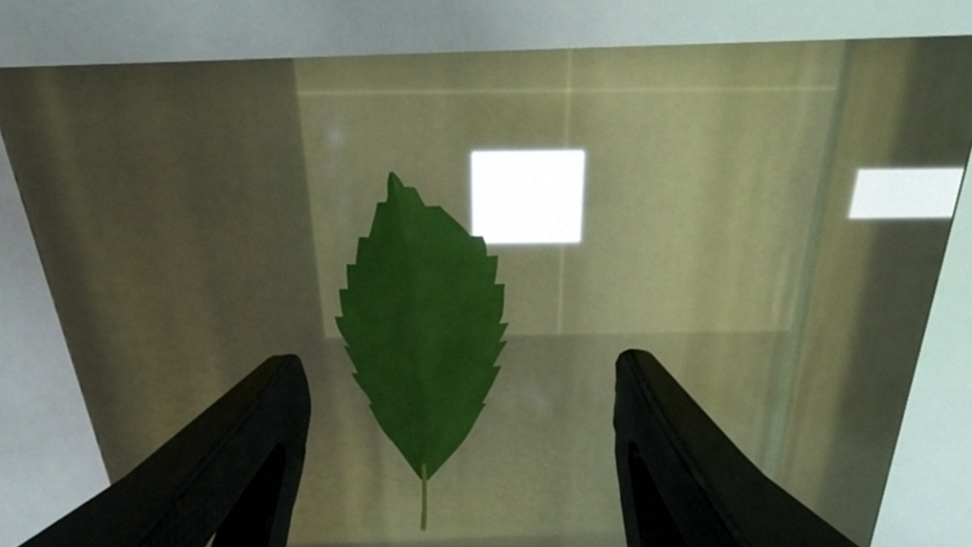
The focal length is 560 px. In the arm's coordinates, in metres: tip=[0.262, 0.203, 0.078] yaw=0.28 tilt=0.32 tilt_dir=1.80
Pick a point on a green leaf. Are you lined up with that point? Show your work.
Green leaf: pixel (435, 329)
Spot straight below the gripper: (462, 321)
Offset right in the image ≈ -0.006 m
Offset up in the image ≈ 0.000 m
Image right, in the arm's axes = (cos(yaw), sin(yaw)) = (cos(0.28), sin(0.28)) = (0.961, 0.276)
Image up, in the arm's axes = (-sin(yaw), cos(yaw)) = (-0.276, 0.961)
Move = offset right · image right + offset up · image up = -0.006 · (0.961, 0.276) + 0.000 · (-0.276, 0.961) = (-0.006, -0.002) m
Goal = tip + move = (0.262, 0.203) + (-0.006, -0.002) = (0.256, 0.201) m
Length of the move = √((-0.006)² + (-0.002)²) = 0.006 m
Lined up (within 0.02 m)? 0.006 < 0.02, so yes
